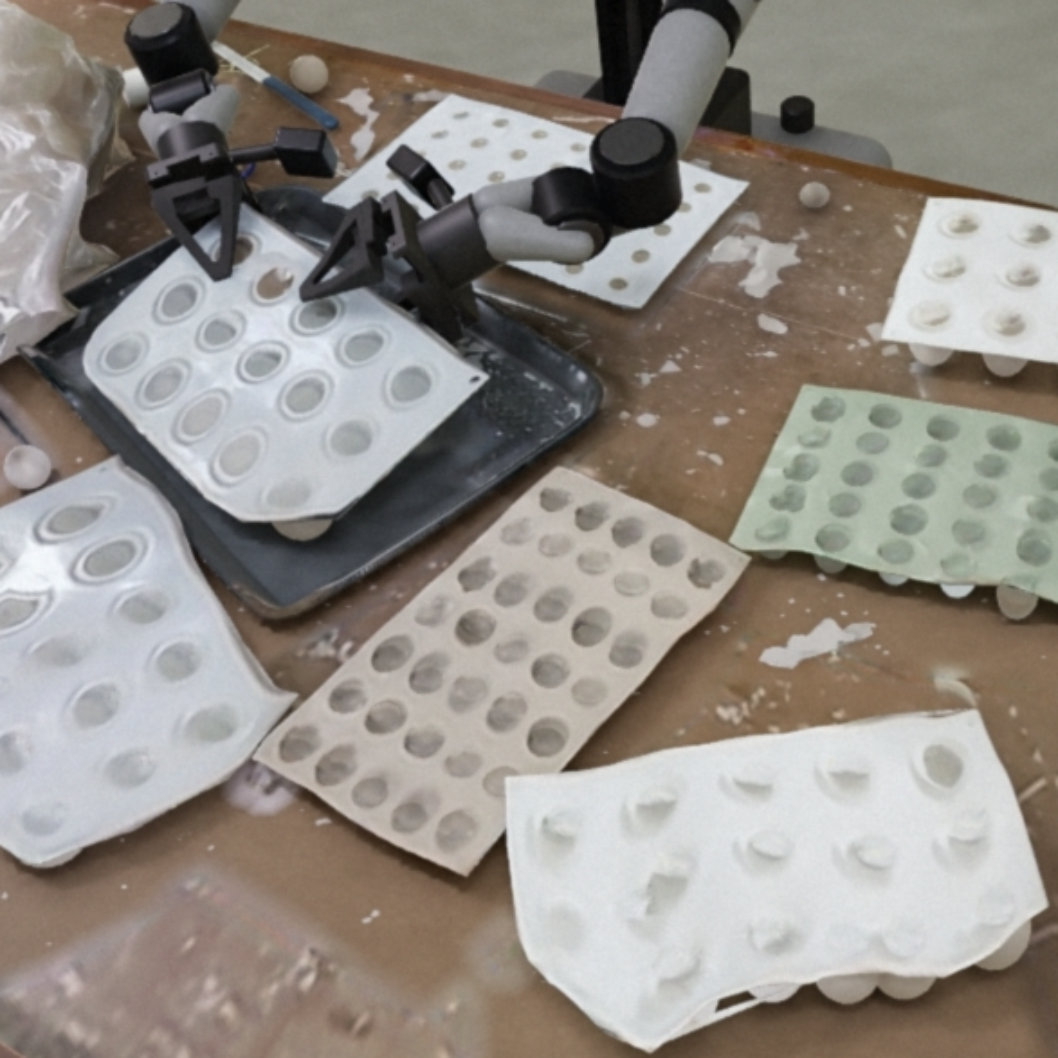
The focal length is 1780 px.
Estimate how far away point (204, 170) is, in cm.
140.0
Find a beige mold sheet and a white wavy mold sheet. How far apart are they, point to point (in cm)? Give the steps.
Beige mold sheet: at (519, 592), depth ≈ 119.2 cm
White wavy mold sheet: at (729, 840), depth ≈ 100.9 cm
Offset across the image ≈ 19.3 cm
Depth offset = 119.2 - 100.9 = 18.3 cm
Total distance = √(offset across the image² + depth offset²) = √(19.3² + 18.3²) = 26.6 cm
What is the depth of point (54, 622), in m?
1.18
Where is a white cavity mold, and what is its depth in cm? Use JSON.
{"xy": [316, 392], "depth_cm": 128.7}
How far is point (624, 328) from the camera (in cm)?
141.1
